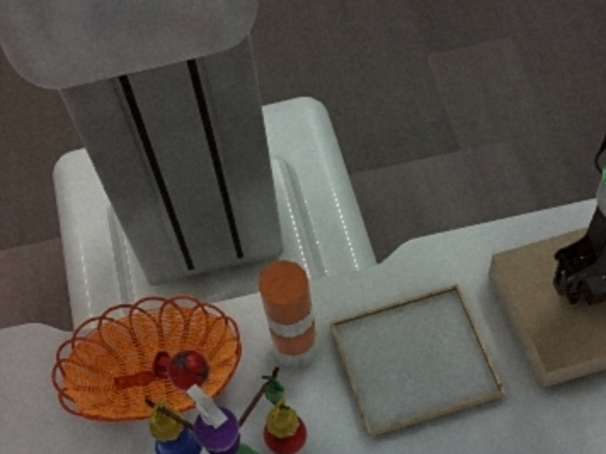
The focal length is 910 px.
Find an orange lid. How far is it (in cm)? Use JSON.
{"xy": [280, 283], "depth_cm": 76.5}
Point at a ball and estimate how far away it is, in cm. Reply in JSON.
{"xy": [281, 444], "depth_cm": 79.1}
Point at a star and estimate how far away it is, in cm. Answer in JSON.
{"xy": [218, 417], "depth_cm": 58.7}
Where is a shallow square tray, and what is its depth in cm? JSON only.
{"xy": [428, 366], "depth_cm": 85.9}
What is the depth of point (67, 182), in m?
1.543
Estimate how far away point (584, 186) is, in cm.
180.9
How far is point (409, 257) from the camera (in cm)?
92.0
